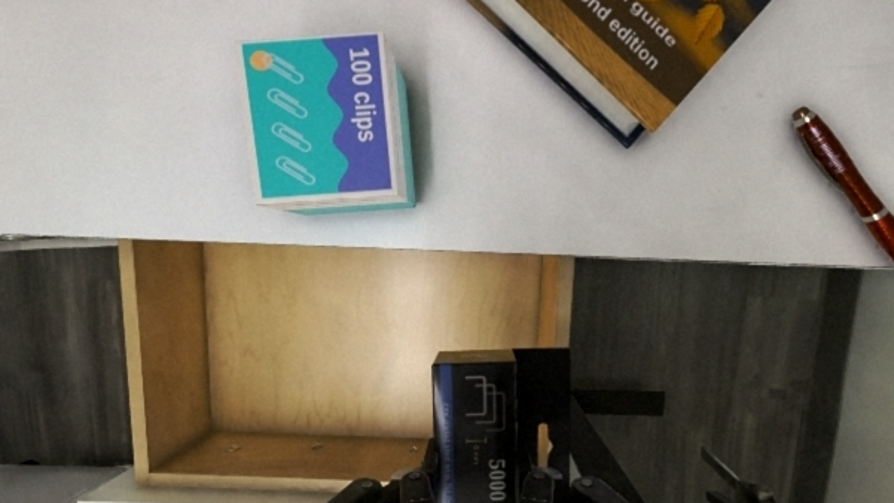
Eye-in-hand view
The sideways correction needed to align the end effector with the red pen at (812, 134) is 19.8 centimetres to the right.
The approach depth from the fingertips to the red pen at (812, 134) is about 3.6 centimetres.
